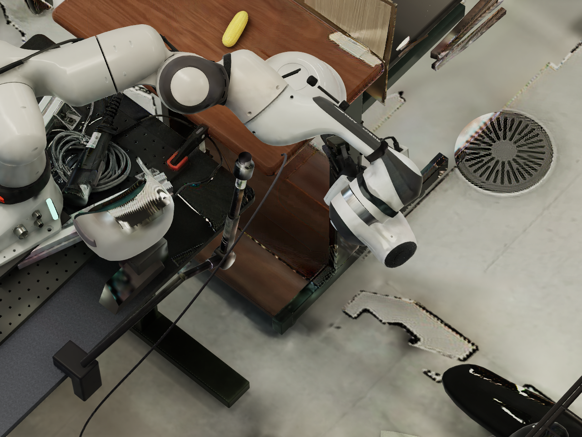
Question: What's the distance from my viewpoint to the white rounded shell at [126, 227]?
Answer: roughly 14.1 ft

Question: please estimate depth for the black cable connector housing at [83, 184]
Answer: roughly 14.6 ft

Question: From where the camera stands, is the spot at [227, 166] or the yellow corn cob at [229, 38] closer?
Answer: the yellow corn cob at [229, 38]

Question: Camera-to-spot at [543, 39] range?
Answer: roughly 18.4 ft

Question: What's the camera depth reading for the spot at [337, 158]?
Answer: roughly 14.5 ft

